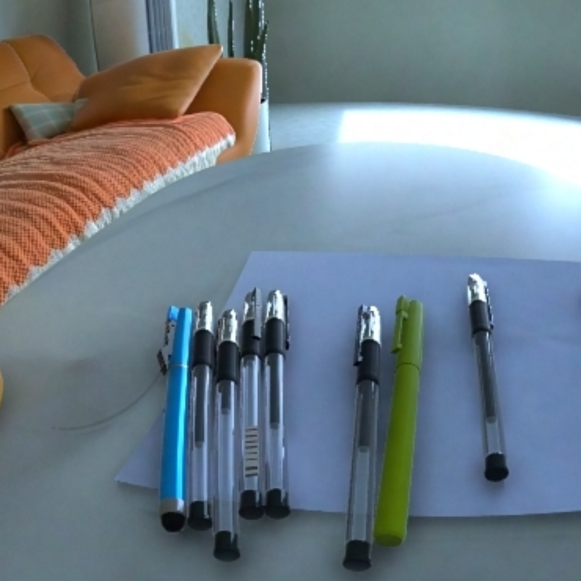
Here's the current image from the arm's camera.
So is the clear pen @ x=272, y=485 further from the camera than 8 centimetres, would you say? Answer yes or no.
Yes
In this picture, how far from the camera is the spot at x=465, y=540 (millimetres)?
143 millimetres
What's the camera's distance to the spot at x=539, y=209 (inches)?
15.4 inches
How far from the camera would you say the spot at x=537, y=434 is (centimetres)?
17.5 centimetres
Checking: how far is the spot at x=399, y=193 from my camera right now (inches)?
17.4 inches
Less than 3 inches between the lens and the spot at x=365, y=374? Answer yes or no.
No
